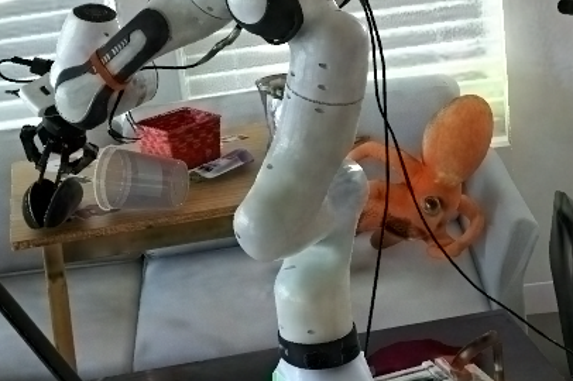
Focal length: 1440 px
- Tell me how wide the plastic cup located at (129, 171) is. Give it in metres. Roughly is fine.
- 0.1 m
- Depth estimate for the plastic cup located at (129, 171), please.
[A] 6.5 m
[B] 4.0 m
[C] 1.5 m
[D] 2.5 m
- D
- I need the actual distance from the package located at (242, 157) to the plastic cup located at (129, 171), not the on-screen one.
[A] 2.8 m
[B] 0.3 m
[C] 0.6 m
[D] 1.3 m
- B
